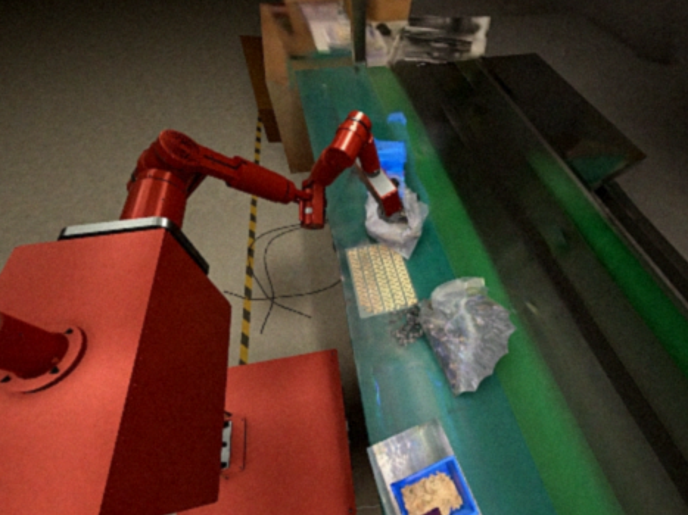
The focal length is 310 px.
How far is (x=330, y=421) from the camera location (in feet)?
3.715

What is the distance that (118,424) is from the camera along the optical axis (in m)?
0.295

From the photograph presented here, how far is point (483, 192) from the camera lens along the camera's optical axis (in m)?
1.128

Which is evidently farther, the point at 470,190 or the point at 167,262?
the point at 470,190

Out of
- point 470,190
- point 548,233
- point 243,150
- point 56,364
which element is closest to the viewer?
point 56,364

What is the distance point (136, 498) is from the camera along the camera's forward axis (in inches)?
11.73

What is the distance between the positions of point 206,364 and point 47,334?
0.188 m

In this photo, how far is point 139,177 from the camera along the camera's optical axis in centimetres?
57.1

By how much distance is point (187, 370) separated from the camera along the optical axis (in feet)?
1.376

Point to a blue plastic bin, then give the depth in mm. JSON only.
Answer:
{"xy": [467, 506], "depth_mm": 568}

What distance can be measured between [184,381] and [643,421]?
3.301ft

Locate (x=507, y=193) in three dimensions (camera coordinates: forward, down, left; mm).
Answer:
(1119, -251, -649)

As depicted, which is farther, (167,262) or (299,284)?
(299,284)

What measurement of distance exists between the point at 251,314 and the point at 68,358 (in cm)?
140.2

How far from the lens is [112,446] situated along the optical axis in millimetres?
286

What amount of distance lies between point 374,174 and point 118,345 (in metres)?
0.548

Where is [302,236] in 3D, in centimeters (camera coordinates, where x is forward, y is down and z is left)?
(197.7, -13.5, 22.3)

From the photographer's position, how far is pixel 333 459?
41.83 inches
